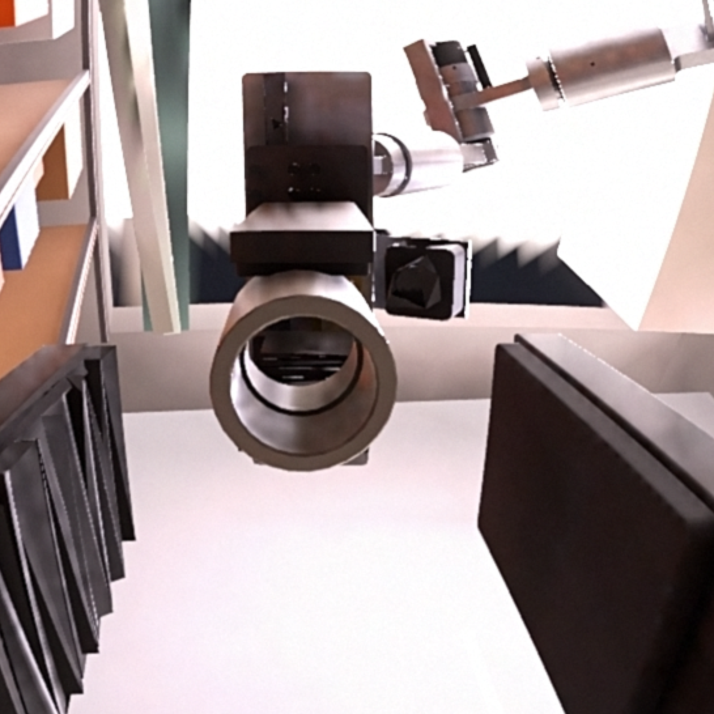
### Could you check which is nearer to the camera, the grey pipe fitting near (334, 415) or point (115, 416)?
point (115, 416)

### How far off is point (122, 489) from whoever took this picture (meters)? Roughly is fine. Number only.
0.08

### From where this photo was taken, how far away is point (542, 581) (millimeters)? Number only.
64

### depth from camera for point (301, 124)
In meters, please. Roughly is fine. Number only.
0.21

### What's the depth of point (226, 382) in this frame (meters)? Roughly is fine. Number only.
0.11

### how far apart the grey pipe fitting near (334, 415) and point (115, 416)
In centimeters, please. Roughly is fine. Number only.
6

